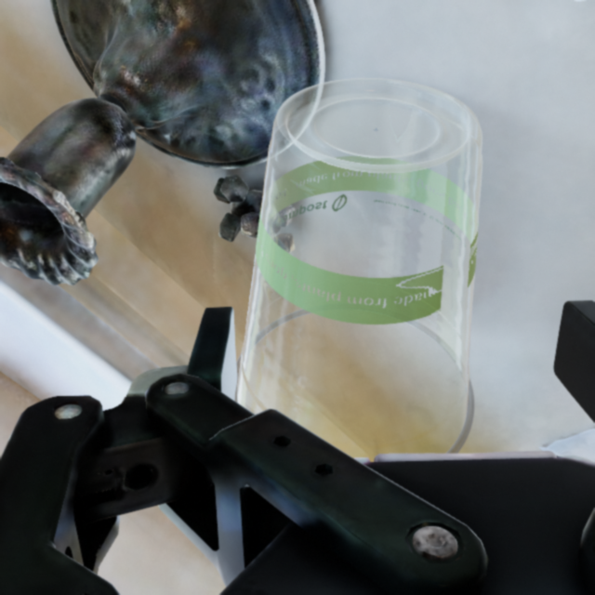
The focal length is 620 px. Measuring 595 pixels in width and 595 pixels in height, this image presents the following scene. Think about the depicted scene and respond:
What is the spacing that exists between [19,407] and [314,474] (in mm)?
247

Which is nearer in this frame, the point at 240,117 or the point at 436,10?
the point at 436,10

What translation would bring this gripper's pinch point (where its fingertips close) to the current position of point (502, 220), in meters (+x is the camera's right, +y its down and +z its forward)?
(0.042, -0.031, 0.031)

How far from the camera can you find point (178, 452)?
0.113 m

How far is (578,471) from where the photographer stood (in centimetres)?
9.6

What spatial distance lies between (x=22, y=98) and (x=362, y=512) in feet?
0.766

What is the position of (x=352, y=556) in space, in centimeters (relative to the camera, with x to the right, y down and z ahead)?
(0.7, 3.2, 7.6)

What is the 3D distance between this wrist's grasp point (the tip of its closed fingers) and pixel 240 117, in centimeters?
8.2

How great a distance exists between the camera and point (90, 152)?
0.496 feet

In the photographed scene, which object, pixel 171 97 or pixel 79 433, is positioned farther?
pixel 171 97

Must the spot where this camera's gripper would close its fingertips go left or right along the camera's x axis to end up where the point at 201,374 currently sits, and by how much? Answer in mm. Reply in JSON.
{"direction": "left", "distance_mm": 45}

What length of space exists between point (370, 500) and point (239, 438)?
2.3cm

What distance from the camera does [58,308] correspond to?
0.760ft

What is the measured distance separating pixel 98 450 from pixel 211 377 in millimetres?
26

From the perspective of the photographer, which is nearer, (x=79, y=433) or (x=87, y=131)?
(x=79, y=433)

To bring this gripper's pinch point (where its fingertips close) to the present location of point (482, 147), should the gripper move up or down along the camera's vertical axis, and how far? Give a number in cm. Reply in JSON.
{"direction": "up", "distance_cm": 5.1}

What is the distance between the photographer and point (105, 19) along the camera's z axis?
187 mm

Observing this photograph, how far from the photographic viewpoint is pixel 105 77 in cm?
17.4

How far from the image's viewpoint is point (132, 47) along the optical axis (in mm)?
173

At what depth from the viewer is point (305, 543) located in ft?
0.272

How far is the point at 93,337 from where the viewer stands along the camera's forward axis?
238 mm

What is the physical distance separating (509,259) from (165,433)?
0.148 metres

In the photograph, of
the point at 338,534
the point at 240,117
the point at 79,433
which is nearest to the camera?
the point at 338,534

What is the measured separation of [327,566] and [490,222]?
0.153 m

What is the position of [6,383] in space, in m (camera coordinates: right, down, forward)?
(-0.136, 0.040, 0.291)

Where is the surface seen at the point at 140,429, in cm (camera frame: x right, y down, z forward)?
(-2.8, 2.4, 11.2)

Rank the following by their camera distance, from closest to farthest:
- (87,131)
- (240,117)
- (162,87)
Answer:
(87,131), (162,87), (240,117)
